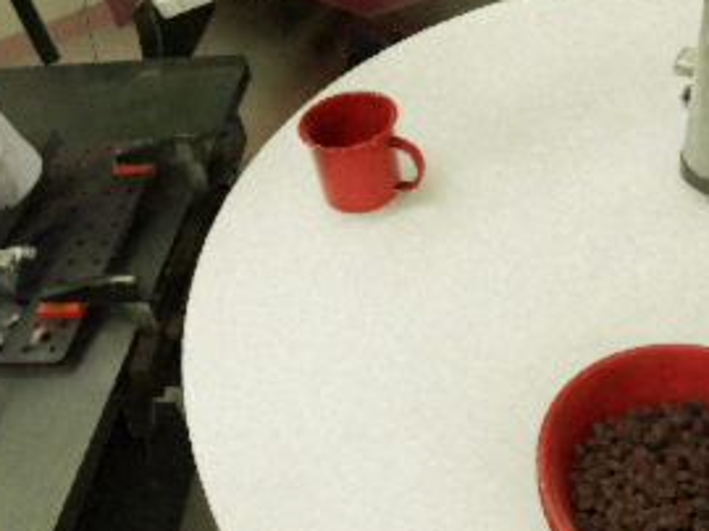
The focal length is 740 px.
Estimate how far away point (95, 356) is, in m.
0.644
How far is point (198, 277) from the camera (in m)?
0.676
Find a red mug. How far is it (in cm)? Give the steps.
Location: (340, 161)
Edges: (332, 95), (387, 205)
Span in the image = √((387 - 332)² + (205 - 95)²) = 123 px
Actual span ≈ 11.6 cm
Depth = focal length × actual span / span in the image = 740 × 11.6 / 123 = 69.8 cm
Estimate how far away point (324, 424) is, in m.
0.535
